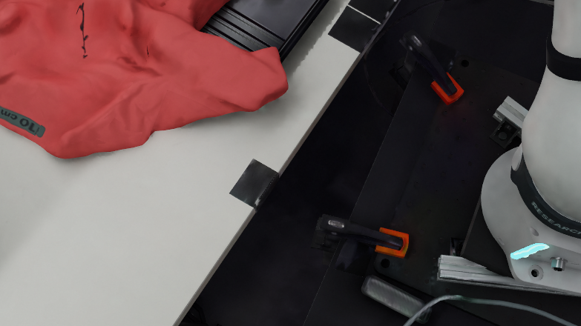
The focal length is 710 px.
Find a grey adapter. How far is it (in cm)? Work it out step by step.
Position in the image: (406, 307)
Endpoints: (363, 282), (418, 310)
Size in the image = √((418 - 363)² + (310 - 282)²) = 62 px
True size ≈ 6.7 cm
Distance = focal length · true size / size in the image = 710 · 6.7 / 62 = 76.7 cm
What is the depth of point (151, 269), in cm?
78.2
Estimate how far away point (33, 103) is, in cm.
82.9
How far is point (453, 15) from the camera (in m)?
0.97
